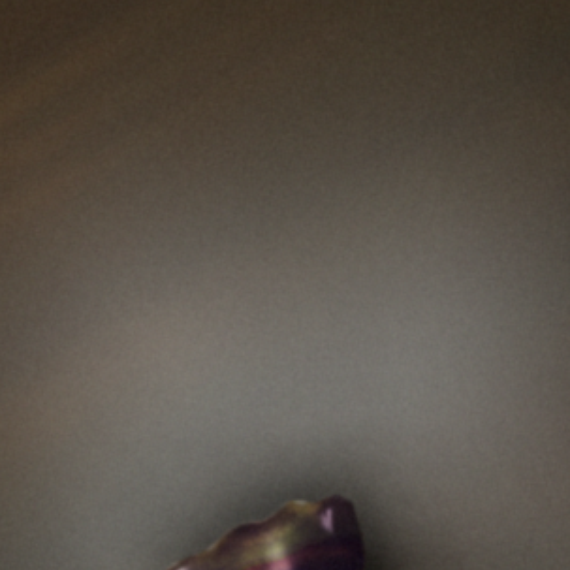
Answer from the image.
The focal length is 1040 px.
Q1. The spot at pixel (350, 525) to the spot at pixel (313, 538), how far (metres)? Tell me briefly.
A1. About 0.005 m.

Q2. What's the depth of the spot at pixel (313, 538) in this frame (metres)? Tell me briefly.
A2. 0.116 m, roughly.

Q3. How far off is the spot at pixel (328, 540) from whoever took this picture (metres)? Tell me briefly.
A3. Its depth is about 0.116 m.

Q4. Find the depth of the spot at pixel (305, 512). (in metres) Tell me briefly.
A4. The spot at pixel (305, 512) sits about 0.117 m away.

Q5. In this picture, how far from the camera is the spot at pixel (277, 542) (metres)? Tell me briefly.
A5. The spot at pixel (277, 542) sits about 0.115 m away.

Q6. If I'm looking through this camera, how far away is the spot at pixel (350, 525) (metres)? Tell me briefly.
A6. I'd say 0.118 m.

